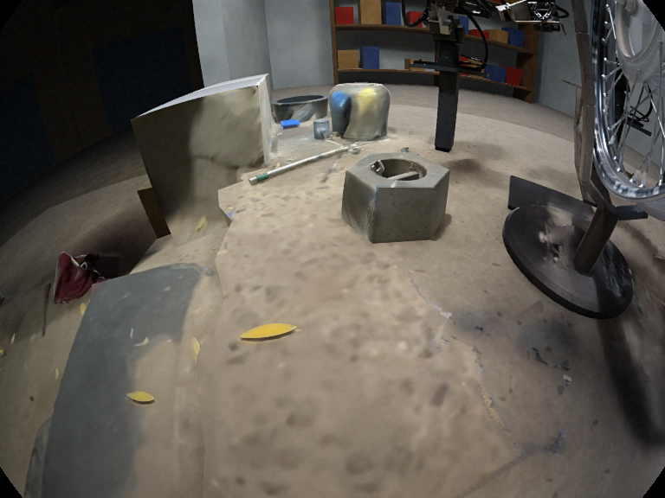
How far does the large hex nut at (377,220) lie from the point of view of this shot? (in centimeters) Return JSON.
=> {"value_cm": 40.6}
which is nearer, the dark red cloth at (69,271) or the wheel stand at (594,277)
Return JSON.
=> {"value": "wheel stand"}
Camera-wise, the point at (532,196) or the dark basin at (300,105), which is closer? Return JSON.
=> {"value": "point at (532,196)"}
